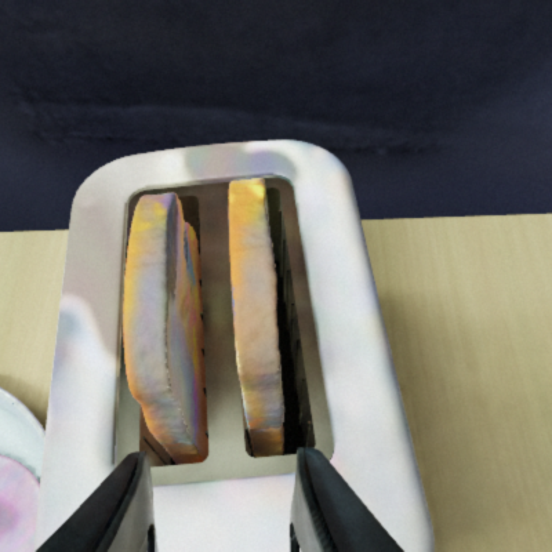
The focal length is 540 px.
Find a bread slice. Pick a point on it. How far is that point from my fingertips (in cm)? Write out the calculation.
Where the fingertips would meet: at (219, 482), depth ~ 9.7 cm
Bread slice: at (269, 439), depth ~ 21.8 cm
Forward = object depth - fingertip depth = 21.8 - 9.7 = 12.1 cm
Right of the fingertips ~ 1.6 cm
Down from the fingertips ~ 2.9 cm
Distance = sqrt(forward**2 + right**2 + down**2) = sqrt(12.1**2 + 1.6**2 + 2.9**2) = 12.5 cm
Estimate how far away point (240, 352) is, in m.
0.161
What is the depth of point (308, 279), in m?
0.223
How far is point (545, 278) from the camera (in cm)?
39.5
